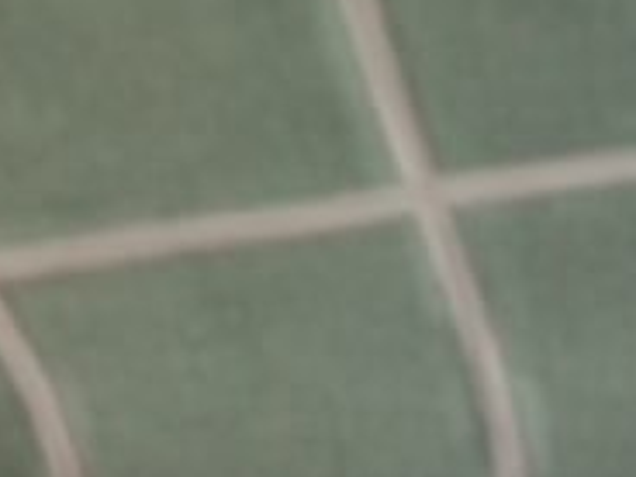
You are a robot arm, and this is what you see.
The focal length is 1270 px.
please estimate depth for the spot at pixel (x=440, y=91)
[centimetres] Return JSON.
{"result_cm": 9.3}

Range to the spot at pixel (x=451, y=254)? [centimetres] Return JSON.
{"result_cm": 10.0}

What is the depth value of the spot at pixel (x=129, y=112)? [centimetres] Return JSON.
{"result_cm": 9.7}

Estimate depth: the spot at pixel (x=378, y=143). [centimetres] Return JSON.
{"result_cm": 9.5}

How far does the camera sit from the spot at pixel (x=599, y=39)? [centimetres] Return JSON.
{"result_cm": 9.0}

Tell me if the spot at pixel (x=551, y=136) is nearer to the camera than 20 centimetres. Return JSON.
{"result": true}

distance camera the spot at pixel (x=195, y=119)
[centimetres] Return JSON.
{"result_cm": 9.6}

